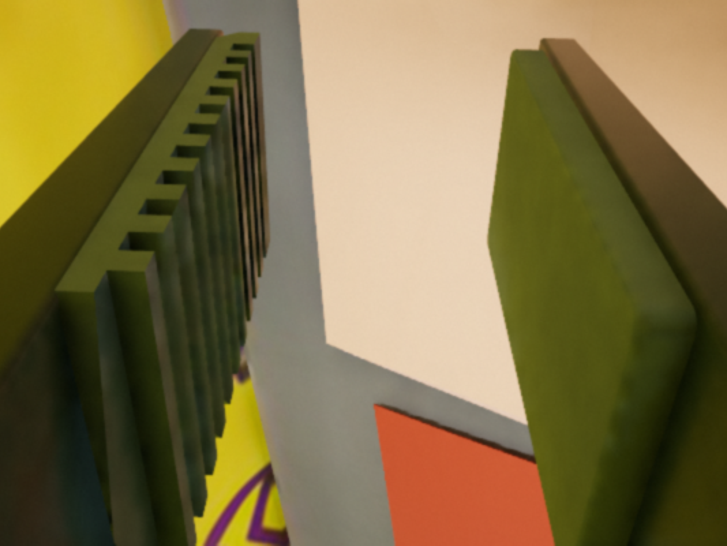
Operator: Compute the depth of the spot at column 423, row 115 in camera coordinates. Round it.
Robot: 18 centimetres
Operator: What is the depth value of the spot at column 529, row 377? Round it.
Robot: 6 centimetres
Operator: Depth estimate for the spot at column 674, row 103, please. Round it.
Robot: 14 centimetres
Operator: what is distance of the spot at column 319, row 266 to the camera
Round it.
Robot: 22 centimetres
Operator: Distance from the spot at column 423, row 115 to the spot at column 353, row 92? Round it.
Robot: 2 centimetres
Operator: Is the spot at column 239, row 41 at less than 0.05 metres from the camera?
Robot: no
